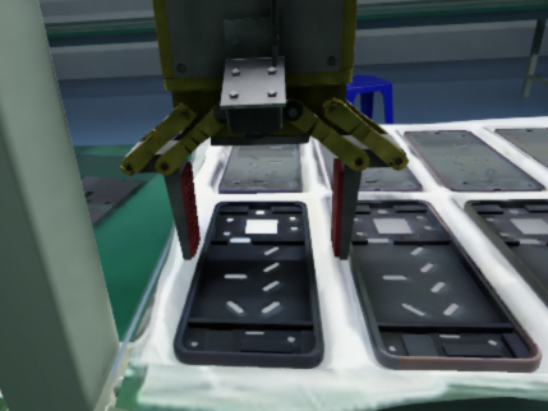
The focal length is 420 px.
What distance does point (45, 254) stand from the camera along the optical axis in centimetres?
15.7

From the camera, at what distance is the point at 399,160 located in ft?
0.741

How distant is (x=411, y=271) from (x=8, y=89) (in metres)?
0.236

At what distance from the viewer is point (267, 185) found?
0.375 metres

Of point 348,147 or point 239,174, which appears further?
point 239,174

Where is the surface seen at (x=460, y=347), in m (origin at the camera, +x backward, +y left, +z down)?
(-0.215, -0.089, 0.068)

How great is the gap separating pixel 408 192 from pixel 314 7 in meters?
0.211

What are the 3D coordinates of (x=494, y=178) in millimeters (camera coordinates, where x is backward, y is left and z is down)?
(-384, -189, -24)

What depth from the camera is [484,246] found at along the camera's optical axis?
0.922 ft

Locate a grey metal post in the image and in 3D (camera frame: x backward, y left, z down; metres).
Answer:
(47, 351), at (-0.178, 0.098, 0.063)

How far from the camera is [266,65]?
19.0 cm

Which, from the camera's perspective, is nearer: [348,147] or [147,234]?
[348,147]

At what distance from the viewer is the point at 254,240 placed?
29.8 cm

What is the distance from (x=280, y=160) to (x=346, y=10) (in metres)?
0.247

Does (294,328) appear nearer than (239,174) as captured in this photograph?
Yes

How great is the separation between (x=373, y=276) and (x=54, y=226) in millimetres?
185

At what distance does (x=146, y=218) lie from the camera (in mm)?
368

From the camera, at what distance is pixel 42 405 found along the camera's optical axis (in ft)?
0.637
